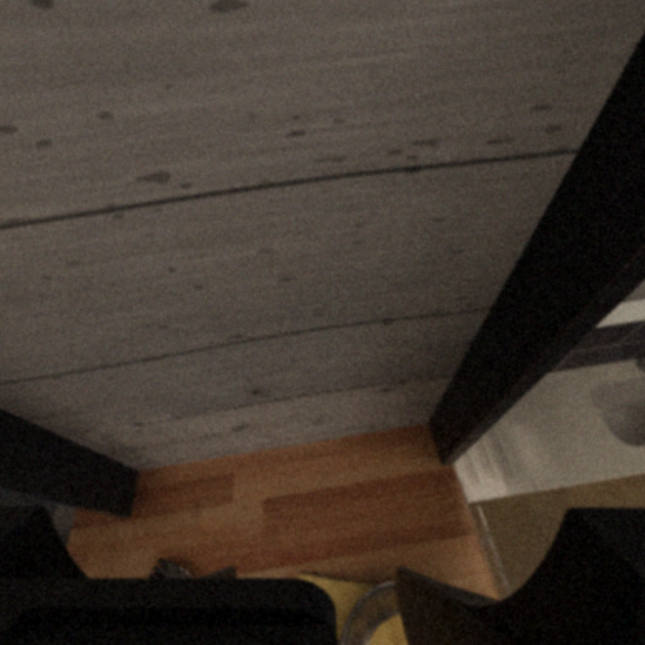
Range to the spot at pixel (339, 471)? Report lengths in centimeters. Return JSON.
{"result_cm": 34.3}
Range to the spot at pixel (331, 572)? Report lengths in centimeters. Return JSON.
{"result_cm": 28.9}
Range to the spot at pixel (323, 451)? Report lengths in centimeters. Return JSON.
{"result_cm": 35.7}
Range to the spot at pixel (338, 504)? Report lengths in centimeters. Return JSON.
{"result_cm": 32.4}
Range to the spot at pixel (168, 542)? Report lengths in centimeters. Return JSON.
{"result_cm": 31.4}
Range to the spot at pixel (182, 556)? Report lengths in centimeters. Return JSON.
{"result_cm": 30.6}
